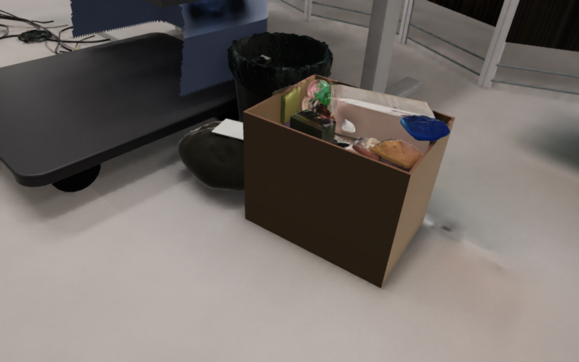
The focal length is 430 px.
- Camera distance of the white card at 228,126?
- 99.3 cm.
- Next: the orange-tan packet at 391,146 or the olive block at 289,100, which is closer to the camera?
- The orange-tan packet.
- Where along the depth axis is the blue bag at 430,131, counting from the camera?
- 73.6 cm.
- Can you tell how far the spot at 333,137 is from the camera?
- 87.5 cm.
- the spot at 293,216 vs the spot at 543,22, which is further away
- The spot at 543,22.
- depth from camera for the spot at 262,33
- 113.1 cm.
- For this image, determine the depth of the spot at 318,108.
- 88.7 cm.
